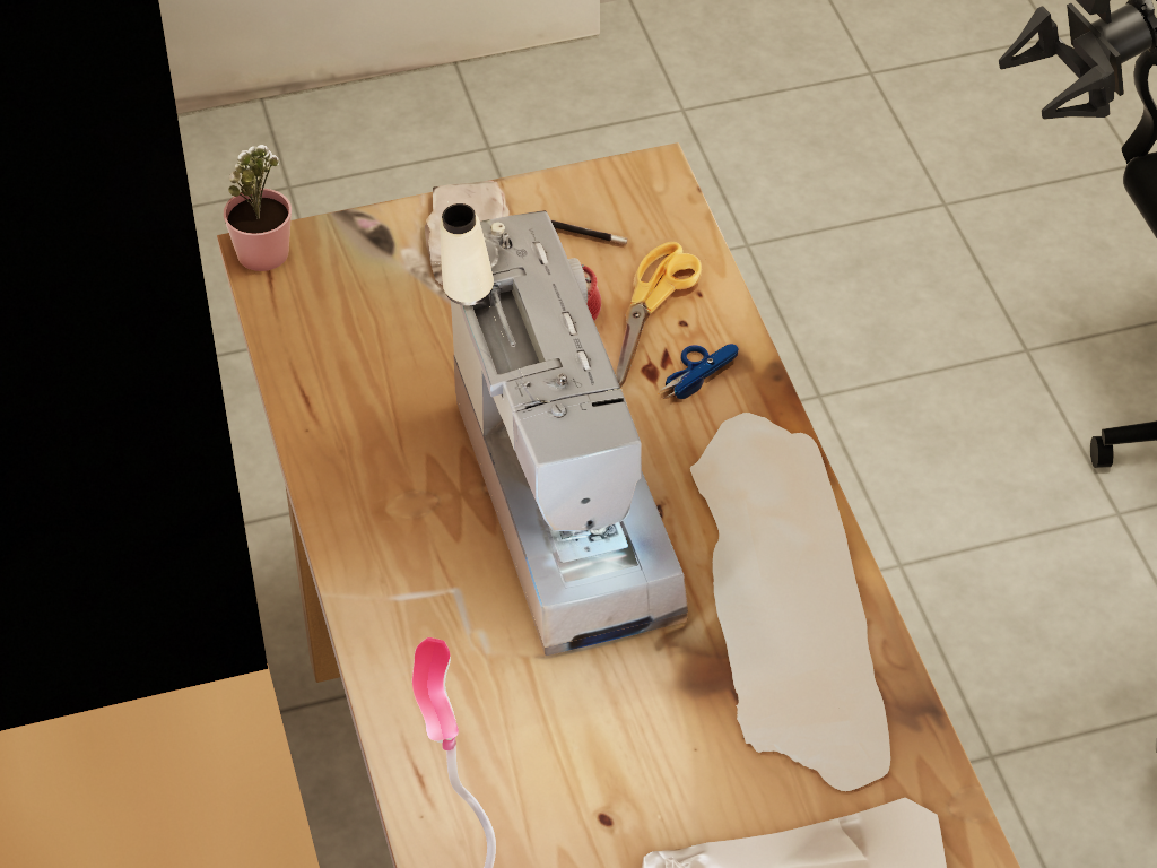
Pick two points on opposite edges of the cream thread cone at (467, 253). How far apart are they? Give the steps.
Real span ≈ 4.9 cm
Opposite edges: (440, 256), (486, 252)
Apparent span = √((486 − 440)² + (256 − 252)²) = 46 px
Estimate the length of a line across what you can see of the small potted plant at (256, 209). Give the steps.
Real span ≈ 8.3 cm
Opposite edges: (223, 218), (289, 201)
Apparent span = √((289 − 223)² + (218 − 201)²) = 68 px
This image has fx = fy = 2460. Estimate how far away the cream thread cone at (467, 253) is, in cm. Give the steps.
Distance = focal length × real span / apparent span = 2460 × 4.9 / 46 = 262.0 cm
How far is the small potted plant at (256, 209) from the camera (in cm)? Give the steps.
Distance = focal length × real span / apparent span = 2460 × 8.3 / 68 = 300.3 cm
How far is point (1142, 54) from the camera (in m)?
3.532
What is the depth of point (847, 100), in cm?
444.2
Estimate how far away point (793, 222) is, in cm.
423.4
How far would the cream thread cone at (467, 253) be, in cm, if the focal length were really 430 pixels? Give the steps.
Distance = focal length × real span / apparent span = 430 × 4.9 / 46 = 45.8 cm
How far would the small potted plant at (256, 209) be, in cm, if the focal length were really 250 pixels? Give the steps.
Distance = focal length × real span / apparent span = 250 × 8.3 / 68 = 30.5 cm
